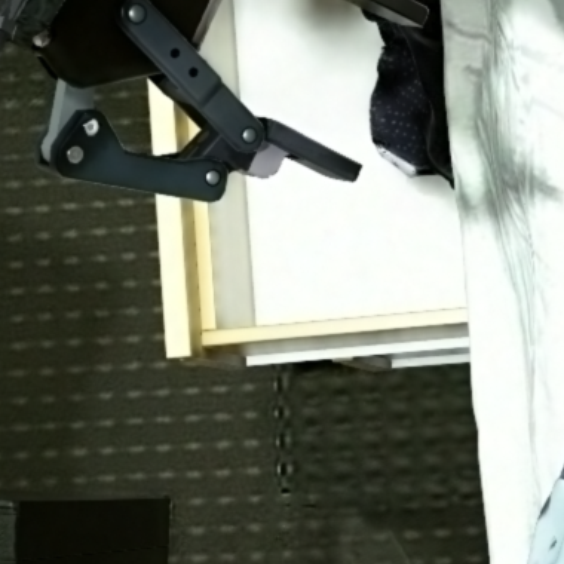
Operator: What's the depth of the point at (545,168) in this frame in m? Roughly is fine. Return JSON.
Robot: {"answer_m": 1.1}
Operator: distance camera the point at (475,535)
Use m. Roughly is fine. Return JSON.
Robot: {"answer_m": 2.2}
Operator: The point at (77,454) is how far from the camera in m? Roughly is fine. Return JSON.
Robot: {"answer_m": 2.3}
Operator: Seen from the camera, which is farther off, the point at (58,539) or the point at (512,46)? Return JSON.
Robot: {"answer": "point at (58,539)"}
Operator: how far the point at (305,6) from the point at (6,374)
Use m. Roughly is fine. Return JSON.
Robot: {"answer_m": 0.5}
